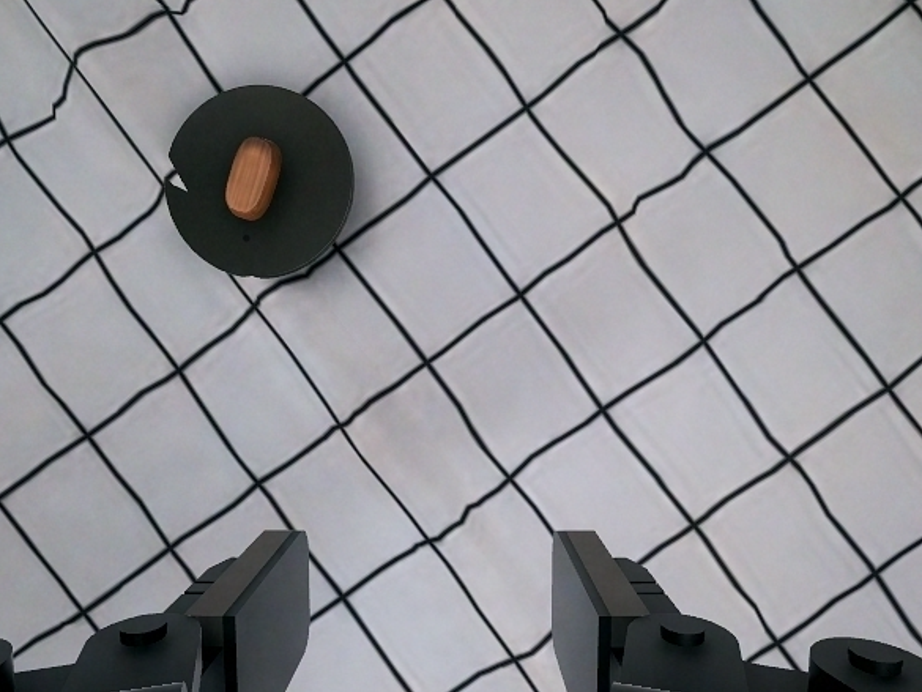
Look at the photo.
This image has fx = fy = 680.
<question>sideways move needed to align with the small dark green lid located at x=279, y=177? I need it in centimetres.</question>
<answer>Left by 5.1 centimetres.</answer>
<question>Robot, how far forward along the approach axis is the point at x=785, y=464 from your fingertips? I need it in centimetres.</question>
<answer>About 10.3 centimetres.</answer>
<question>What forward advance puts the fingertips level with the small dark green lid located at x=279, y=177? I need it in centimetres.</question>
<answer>About 10.3 centimetres.</answer>
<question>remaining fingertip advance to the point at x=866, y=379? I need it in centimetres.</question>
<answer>About 10.4 centimetres.</answer>
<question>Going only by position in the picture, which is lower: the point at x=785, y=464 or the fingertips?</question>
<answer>The fingertips.</answer>
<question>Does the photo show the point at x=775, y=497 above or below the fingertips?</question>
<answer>Above.</answer>
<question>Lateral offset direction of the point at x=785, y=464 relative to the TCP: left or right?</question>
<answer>Right.</answer>
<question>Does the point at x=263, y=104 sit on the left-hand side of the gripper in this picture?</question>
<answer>Yes.</answer>
